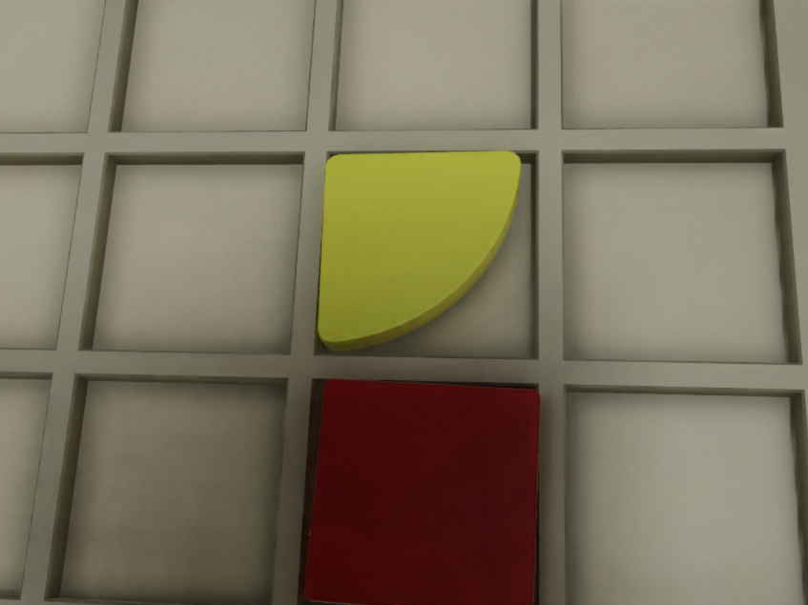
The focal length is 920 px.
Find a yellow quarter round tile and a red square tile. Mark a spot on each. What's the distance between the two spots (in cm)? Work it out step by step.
Yellow quarter round tile: pixel (415, 204), depth ~ 11.2 cm
Red square tile: pixel (423, 532), depth ~ 10.2 cm
Offset across the image ~ 3.8 cm
Depth offset = 11.2 - 10.2 = 1.0 cm
Straight-line distance = sqrt(offset across the image**2 + depth offset**2) = sqrt(3.8**2 + 1.0**2) = 3.9 cm
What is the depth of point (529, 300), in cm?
11.3
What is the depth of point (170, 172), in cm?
12.3
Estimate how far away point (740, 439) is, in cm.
10.6
